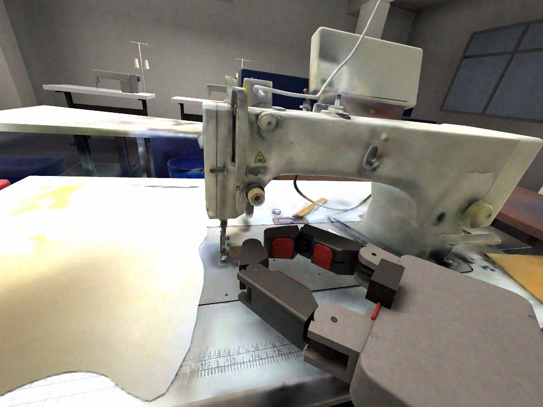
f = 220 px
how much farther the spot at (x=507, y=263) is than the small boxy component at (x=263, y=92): 6.0 inches
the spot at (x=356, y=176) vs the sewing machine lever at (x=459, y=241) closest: The spot at (x=356, y=176)
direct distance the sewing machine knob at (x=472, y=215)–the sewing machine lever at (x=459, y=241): 1.8 inches
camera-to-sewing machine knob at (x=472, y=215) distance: 13.9 inches
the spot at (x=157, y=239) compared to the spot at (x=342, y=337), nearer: The spot at (x=342, y=337)
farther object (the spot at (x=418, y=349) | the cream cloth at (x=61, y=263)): The cream cloth at (x=61, y=263)
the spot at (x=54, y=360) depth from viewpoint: 8.1 inches
